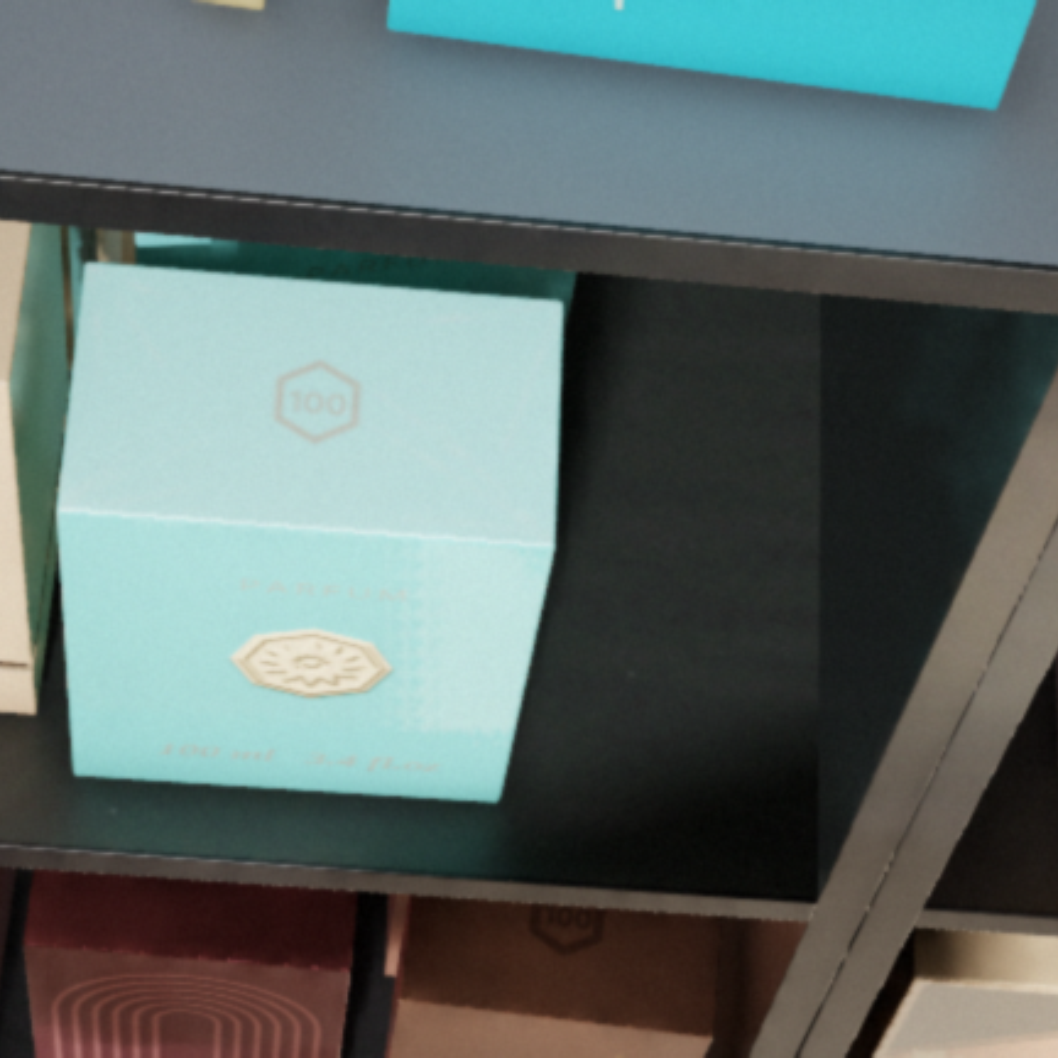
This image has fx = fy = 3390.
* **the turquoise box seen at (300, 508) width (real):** 9.7 cm
